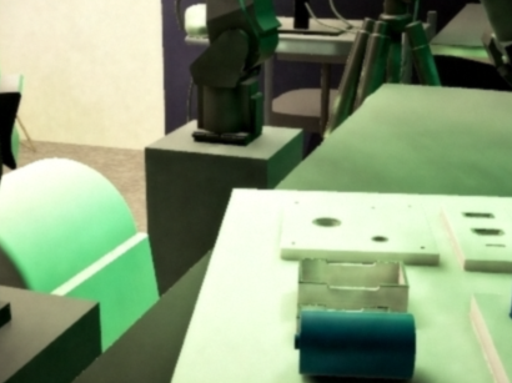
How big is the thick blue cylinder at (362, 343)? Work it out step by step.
True span ≈ 6.1 cm
Opposite edges: (295, 341), (415, 346)
Span in the image = √((415 − 295)² + (346 − 341)²) = 120 px
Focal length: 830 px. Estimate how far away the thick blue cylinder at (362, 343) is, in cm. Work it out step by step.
Distance from the camera = focal length × true span ÷ span in the image = 830 × 6.1 ÷ 120 = 42.2 cm
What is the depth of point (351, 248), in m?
0.575
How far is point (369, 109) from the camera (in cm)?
108.2
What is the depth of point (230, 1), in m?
0.863
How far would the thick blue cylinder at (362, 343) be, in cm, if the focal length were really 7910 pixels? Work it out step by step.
Distance from the camera = focal length × true span ÷ span in the image = 7910 × 6.1 ÷ 120 = 402.1 cm
